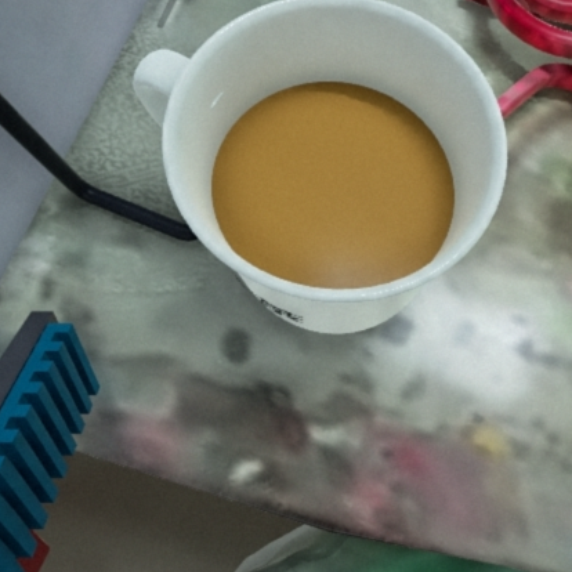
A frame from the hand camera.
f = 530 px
Comparing the point at [15, 105] with the point at [351, 220], the object at greater depth is the point at [15, 105].
In camera coordinates, the point at [337, 299] has a depth of 10.2 cm.
In this image, the depth of the point at [319, 22] is roughly 12.9 cm.
